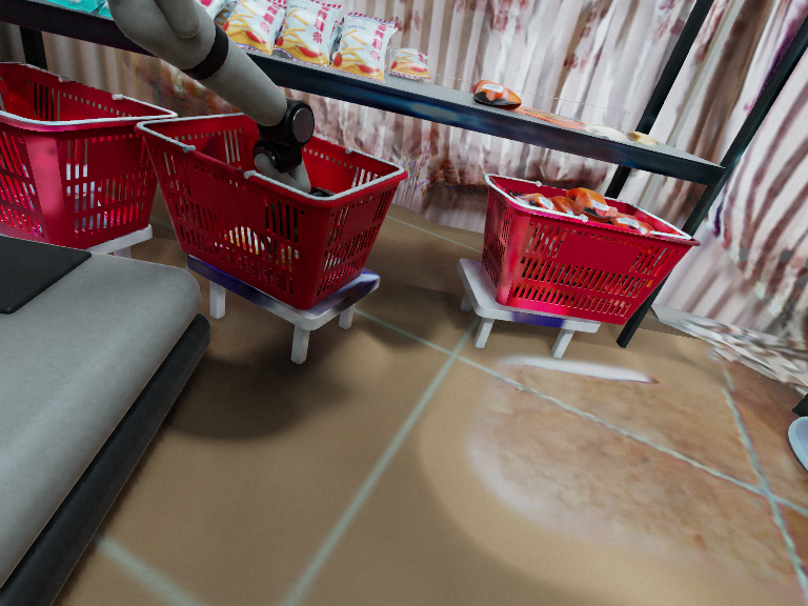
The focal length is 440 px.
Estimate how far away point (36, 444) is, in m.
0.362
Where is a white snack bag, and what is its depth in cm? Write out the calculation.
Pixel: (306, 17)
Edge pixels: (284, 25), (330, 36)
Size in the image = √((330 - 284)² + (36 - 25)²) = 47 px
Physical size ≈ 8.3 cm
Distance from the camera = focal length × physical size / size in the image = 440 × 8.3 / 47 = 77.7 cm
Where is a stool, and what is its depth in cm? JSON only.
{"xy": [361, 287], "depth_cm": 82.8}
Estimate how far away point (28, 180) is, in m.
0.616
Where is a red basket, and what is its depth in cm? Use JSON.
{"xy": [205, 198], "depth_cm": 68.3}
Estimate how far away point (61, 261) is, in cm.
56.0
